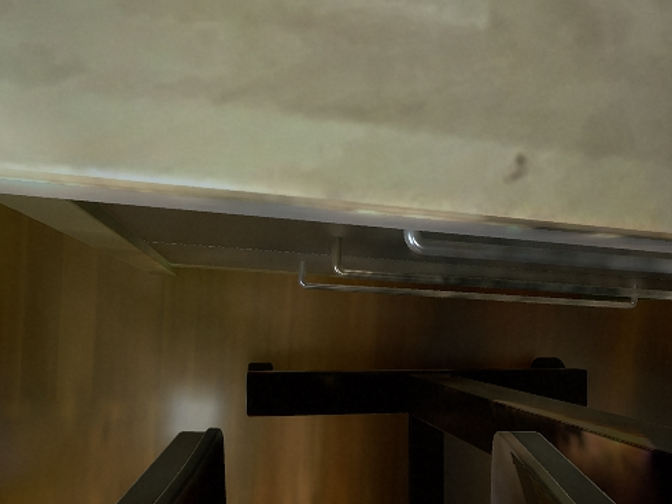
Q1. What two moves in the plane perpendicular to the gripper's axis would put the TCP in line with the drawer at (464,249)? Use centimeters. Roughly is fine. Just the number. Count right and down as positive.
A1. (6, -4)

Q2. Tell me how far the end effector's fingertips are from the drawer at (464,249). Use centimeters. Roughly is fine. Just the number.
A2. 20

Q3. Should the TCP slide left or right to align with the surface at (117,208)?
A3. left

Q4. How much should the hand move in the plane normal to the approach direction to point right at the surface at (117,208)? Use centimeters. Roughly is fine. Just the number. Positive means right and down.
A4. (-16, -7)

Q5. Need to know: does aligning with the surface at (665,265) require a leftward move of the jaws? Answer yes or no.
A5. no

